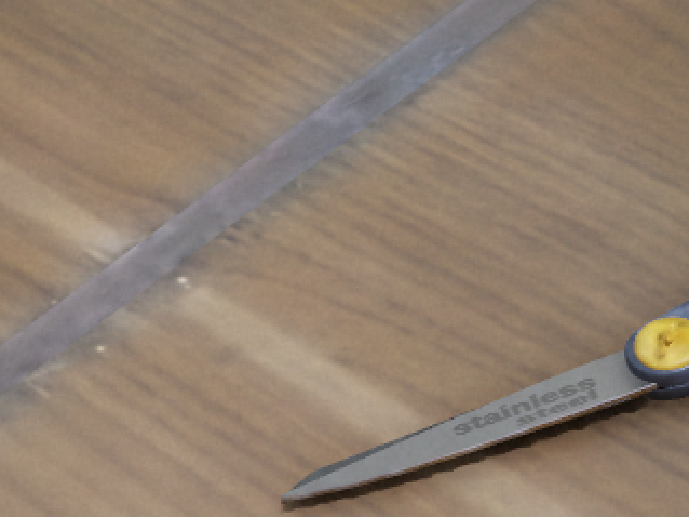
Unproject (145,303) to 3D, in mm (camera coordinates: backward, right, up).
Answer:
(-960, -48, -11)

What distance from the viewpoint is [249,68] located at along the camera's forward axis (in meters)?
1.023

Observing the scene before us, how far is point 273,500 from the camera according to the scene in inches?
35.44

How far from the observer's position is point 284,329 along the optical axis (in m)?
0.944

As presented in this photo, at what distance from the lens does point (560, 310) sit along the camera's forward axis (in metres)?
0.932

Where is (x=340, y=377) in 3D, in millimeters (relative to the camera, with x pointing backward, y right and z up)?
(-928, -1, -28)

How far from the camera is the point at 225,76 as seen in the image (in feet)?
3.353

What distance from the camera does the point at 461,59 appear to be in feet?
3.316

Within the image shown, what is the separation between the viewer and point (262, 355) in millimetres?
938

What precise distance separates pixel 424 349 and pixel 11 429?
10.0cm

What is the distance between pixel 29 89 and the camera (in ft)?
3.385

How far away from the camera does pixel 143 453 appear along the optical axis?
920 millimetres

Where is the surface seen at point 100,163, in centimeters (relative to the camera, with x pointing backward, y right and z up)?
(-100.4, -6.2, 2.4)
